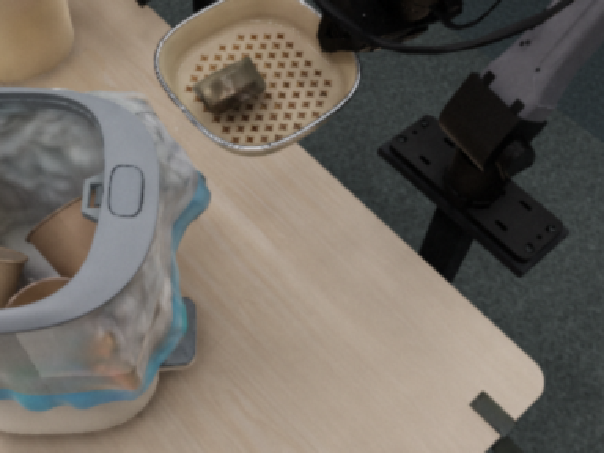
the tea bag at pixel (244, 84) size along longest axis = 2 in.
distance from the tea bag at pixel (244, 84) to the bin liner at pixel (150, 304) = 7 in.
